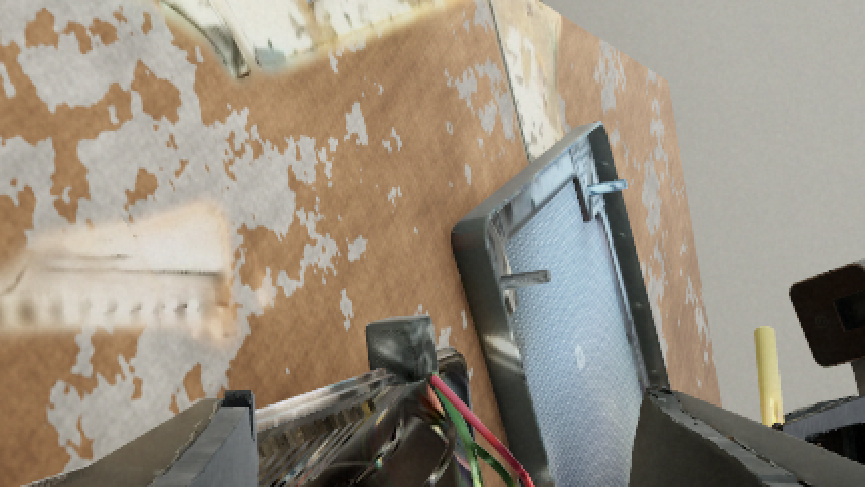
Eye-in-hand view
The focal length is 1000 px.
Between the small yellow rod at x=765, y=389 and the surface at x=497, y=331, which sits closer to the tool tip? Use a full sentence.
For the small yellow rod at x=765, y=389 versus the surface at x=497, y=331, the item nearer the tool tip is the small yellow rod at x=765, y=389.
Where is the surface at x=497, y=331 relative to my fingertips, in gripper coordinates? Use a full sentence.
The TCP reaches the surface at x=497, y=331 after a tool-frame translation of 2.1 inches right, 8.1 inches down and 14.9 inches forward.
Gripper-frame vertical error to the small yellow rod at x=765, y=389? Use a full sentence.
In the tool frame, the vertical correction needed to align with the small yellow rod at x=765, y=389 is 6.1 inches down.
